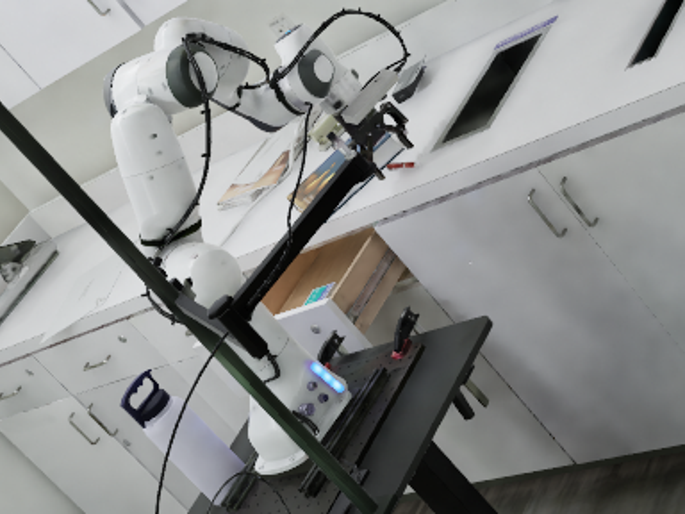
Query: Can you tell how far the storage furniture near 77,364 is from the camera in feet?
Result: Roughly 13.3 feet.
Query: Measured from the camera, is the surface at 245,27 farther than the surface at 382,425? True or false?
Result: True.
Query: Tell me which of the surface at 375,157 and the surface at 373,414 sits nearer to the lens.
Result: The surface at 373,414.
